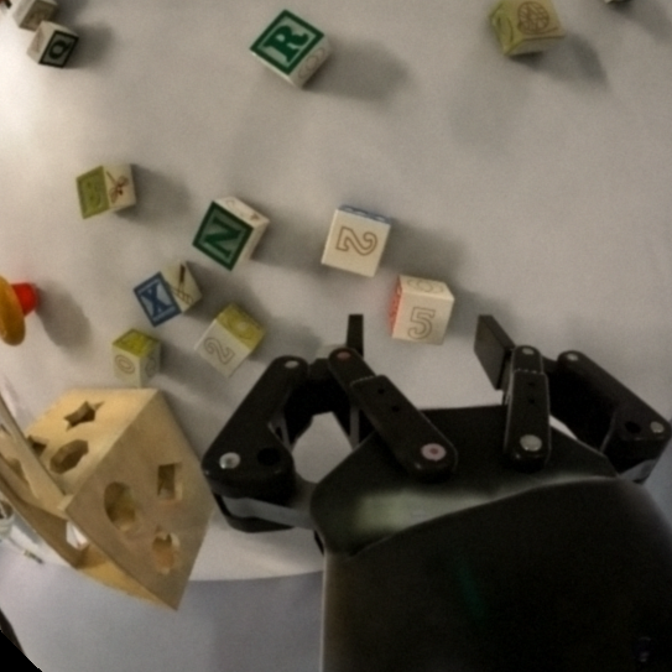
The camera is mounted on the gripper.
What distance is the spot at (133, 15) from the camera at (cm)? About 14.1 centimetres.
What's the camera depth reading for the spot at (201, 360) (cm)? About 25.5 centimetres.
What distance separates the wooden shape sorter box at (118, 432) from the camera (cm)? About 21.9 centimetres.
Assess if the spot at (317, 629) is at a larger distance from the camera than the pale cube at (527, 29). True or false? True.
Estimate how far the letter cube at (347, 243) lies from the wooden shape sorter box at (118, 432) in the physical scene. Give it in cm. About 21.5 centimetres.
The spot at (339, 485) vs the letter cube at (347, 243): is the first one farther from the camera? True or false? False.
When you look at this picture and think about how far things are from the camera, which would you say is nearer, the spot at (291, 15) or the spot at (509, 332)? The spot at (291, 15).
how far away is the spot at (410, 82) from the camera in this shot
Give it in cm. About 15.5 centimetres.
